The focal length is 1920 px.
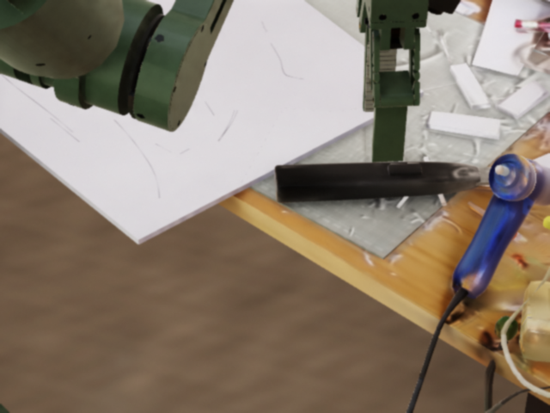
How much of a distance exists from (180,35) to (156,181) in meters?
0.404

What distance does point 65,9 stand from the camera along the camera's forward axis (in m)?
0.936

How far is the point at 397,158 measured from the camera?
144.1cm

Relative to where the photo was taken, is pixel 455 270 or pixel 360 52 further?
pixel 360 52

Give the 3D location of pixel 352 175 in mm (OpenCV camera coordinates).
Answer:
(60, -24, 1485)

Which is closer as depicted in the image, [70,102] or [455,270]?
[70,102]

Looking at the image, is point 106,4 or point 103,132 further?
point 103,132

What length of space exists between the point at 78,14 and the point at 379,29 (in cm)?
43.6

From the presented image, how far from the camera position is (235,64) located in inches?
63.22

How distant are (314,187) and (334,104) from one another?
117 mm

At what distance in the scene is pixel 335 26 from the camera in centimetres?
165.0

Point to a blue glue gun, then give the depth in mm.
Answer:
(480, 264), 1398 mm

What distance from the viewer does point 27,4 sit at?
2.970ft

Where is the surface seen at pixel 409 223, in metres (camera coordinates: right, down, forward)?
(0.103, 0.013, 1.472)

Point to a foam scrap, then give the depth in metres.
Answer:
(458, 122), 1.555 metres

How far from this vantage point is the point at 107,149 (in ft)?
4.988

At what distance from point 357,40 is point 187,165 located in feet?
0.735

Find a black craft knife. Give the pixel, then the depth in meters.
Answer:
(296,176), 1.483 meters

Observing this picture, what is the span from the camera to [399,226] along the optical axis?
146.9cm

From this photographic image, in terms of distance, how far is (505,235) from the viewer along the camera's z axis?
4.608 ft
